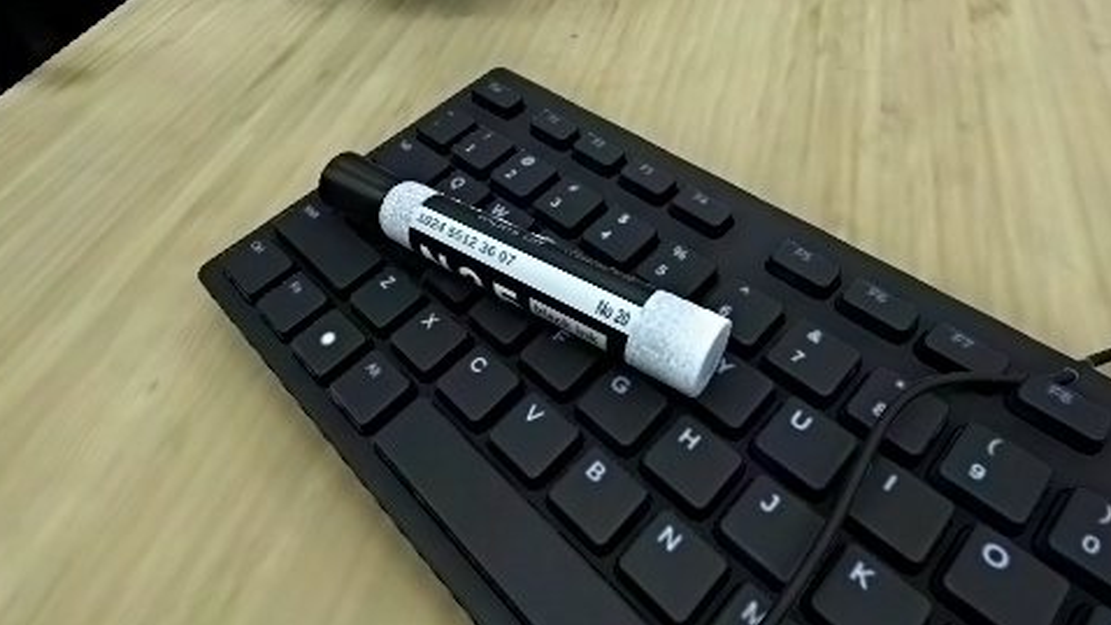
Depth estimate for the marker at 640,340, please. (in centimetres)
13.6 cm

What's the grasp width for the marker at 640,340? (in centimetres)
1.7 cm

